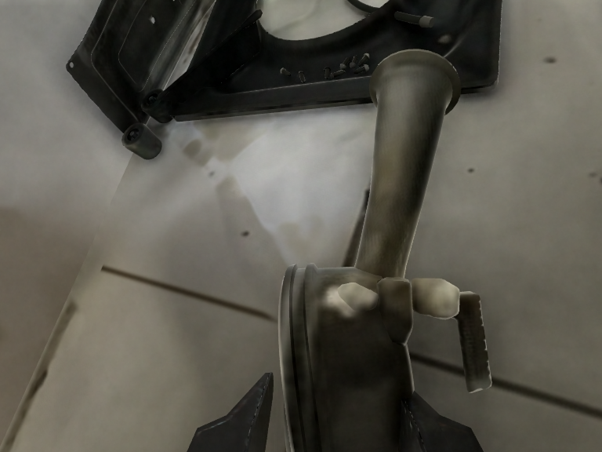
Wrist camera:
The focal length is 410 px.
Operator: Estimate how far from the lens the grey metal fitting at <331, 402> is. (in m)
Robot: 0.096 metres
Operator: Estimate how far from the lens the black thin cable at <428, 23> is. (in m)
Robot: 0.224 metres
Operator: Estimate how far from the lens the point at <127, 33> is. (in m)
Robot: 0.266 metres
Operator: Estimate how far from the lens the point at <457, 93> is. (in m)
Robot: 0.150 metres
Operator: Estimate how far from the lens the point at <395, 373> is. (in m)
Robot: 0.099 metres
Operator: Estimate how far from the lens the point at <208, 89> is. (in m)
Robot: 0.288 metres
